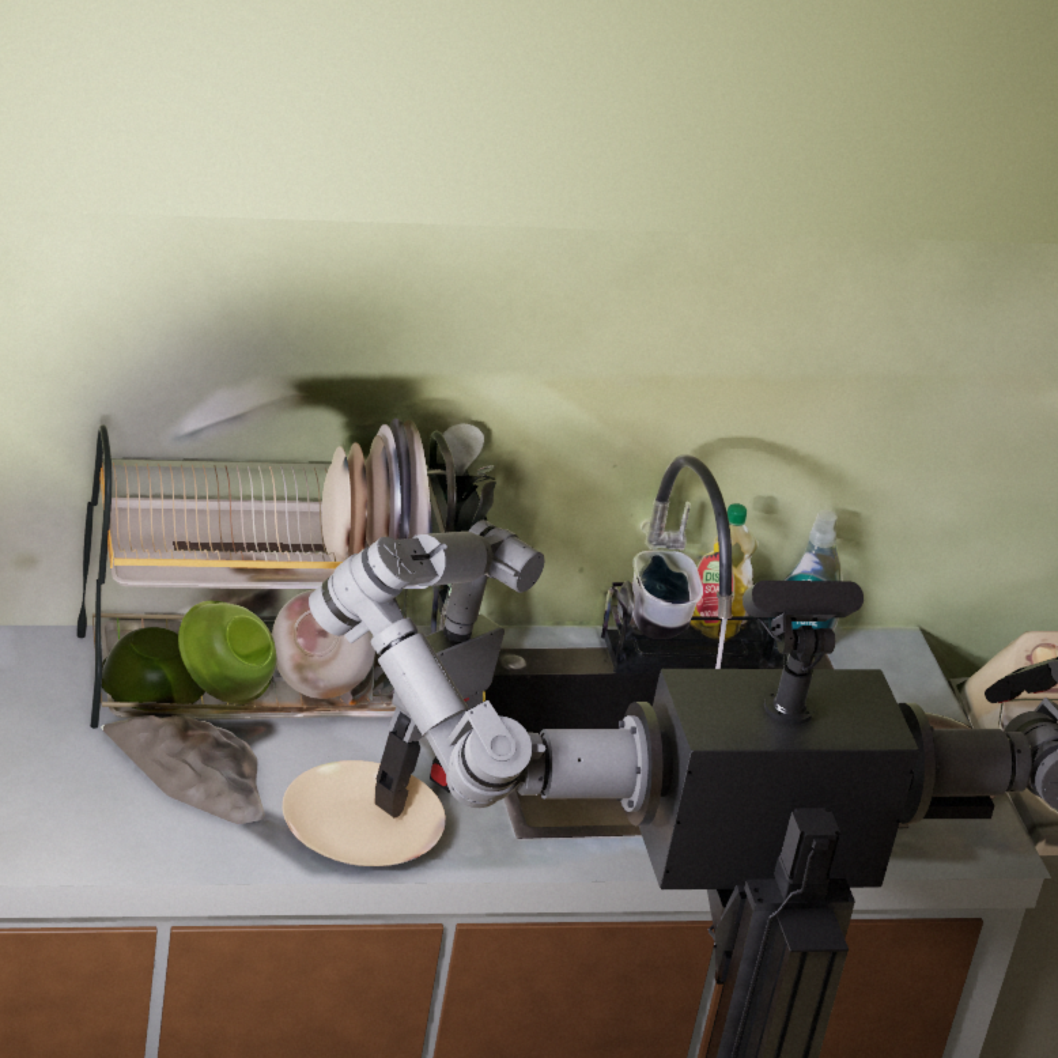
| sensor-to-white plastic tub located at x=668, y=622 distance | 4.8 metres |
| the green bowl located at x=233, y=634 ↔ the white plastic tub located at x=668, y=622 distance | 0.7 metres |
